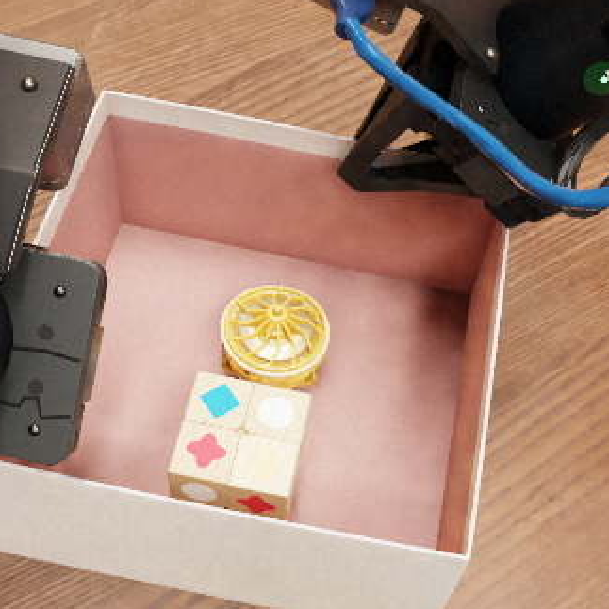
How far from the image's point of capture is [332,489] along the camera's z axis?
0.467 metres

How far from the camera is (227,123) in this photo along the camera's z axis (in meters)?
0.477

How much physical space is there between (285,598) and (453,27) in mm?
232

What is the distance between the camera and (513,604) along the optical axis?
510 millimetres

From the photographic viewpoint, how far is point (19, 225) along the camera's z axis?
1.029 ft

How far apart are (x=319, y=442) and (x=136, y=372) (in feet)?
0.308

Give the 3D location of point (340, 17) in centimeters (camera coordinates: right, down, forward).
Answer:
(1.3, -9.9, 37.1)

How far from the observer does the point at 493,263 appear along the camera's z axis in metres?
0.470

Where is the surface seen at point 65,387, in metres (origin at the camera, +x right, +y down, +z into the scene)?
(-0.075, 0.026, 0.326)

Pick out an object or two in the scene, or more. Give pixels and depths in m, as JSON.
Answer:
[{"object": "yellow round toy", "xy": [268, 327], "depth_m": 0.481}]

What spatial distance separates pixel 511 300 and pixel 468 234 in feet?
0.415

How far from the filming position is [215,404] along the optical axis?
432 millimetres

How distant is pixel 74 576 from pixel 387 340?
0.192 meters

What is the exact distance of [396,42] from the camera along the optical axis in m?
0.732

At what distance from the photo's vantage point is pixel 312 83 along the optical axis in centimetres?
70.2
